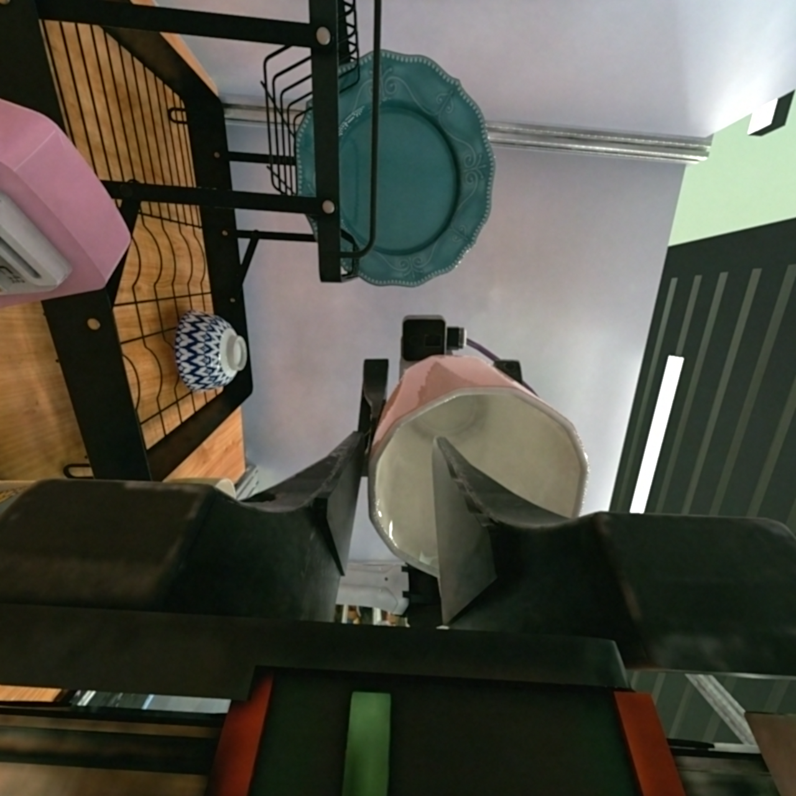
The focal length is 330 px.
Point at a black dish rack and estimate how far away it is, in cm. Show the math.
Pixel: (91, 339)
Opposite edges: (190, 9), (190, 455)
Size in pixels = 455 - 9 = 446 px
Real size: about 38.5 cm
Distance = focal length * real size / size in pixels = 330 * 38.5 / 446 = 28.5 cm
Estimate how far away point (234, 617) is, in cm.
2.6
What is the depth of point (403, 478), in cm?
17.8
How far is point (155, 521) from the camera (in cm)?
3.3
